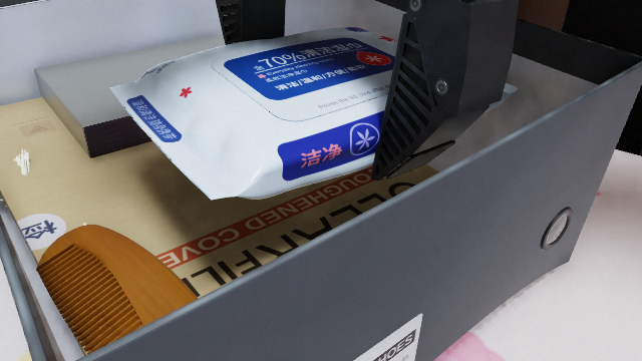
Input: For the white wet wipes pack located at column 336, row 91 and the spot at pixel column 487, row 133, whose distance to the camera is larger?
Output: The spot at pixel column 487, row 133.
Input: Is it the spot at pixel column 630, row 149 or the spot at pixel column 188, row 291 that's closer to the camera?
Output: The spot at pixel column 188, row 291.
Input: Which is the far one, the spot at pixel column 532, row 19 or the spot at pixel column 528, row 194?
Output: The spot at pixel column 532, row 19.
Input: How much distance separates the camera from the spot at pixel column 571, row 234?
Output: 0.259 m.
Input: What is the direct line distance between the spot at pixel column 391, row 238 and the white wet wipes pack located at column 336, row 91?
Output: 0.081 m.
